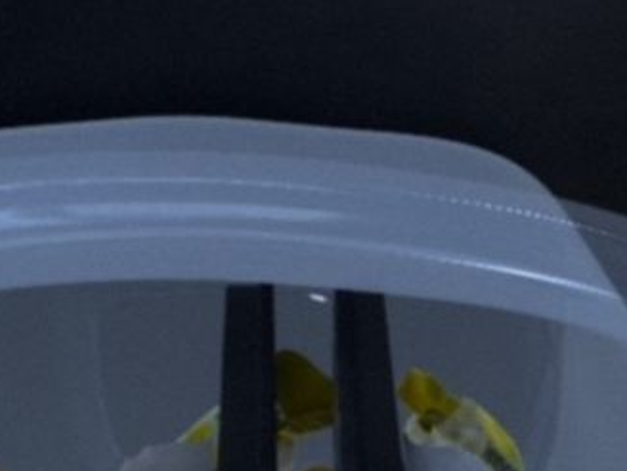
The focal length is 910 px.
what is distance between point <364, 326> and point <503, 37>
Answer in metres. about 0.054 m
From where the camera sits, does point <568, 184> lie nearer than point <289, 364>? Reply YES or NO. NO
Would you say point <532, 60> is behind point <249, 383>, depth-wise, from the camera's view? Reply YES or NO. YES
Figure out whether point <364, 326> or point <580, 173> is nearer the camera. point <364, 326>
Tell me the distance between the camera and point <503, 37>. Answer in metres. about 0.146 m
Distance, point <249, 383> to point <289, 364>? Answer in metres. about 0.018 m
